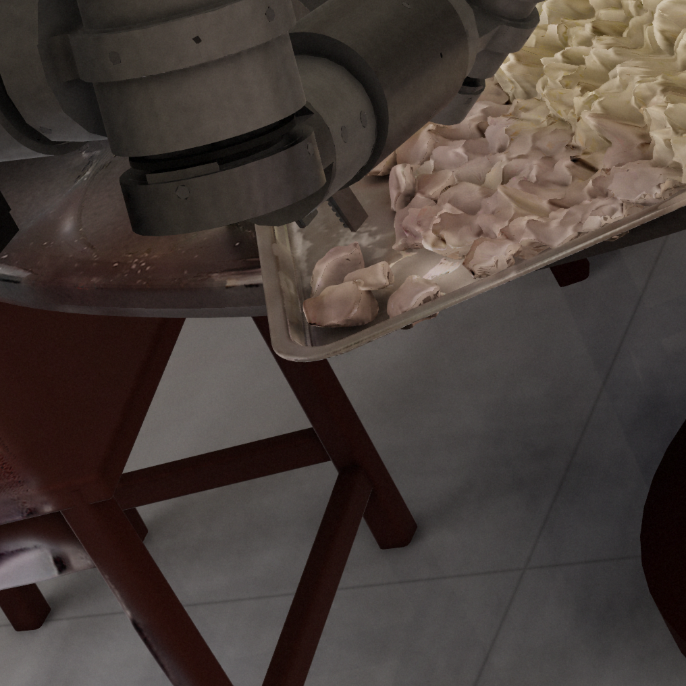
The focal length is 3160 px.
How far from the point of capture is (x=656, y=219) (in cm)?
168.0

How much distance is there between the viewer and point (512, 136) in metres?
1.748

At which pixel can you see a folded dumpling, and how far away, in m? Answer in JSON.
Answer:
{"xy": [428, 182], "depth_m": 1.751}

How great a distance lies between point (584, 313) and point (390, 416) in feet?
0.698

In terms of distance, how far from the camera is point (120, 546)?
2414 millimetres

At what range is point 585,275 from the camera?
10.192ft

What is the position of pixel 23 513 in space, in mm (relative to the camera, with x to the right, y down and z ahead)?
(-244, 130, 2407)

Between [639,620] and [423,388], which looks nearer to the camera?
[639,620]

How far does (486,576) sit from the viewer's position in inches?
109.49

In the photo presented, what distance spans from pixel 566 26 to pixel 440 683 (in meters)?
1.006

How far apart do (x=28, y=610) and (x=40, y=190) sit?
1084mm

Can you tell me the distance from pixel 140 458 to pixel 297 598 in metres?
0.544

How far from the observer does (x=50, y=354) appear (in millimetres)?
2555

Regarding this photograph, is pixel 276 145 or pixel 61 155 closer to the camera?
pixel 276 145

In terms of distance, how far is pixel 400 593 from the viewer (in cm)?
281.8

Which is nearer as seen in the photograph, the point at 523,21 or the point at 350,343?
the point at 523,21

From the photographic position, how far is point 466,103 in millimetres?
1455

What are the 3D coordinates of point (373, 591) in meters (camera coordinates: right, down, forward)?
(0.028, 0.224, 2.838)
